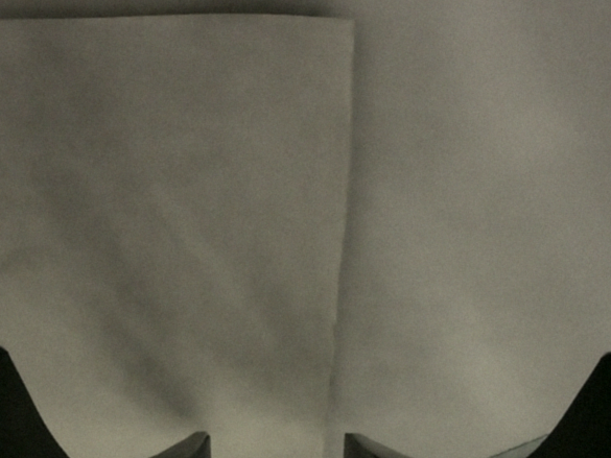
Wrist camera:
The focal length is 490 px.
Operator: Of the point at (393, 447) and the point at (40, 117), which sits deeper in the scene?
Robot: point at (393, 447)
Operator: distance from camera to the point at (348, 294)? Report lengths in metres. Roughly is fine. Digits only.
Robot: 0.13
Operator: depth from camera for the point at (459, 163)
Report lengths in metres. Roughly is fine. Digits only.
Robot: 0.11
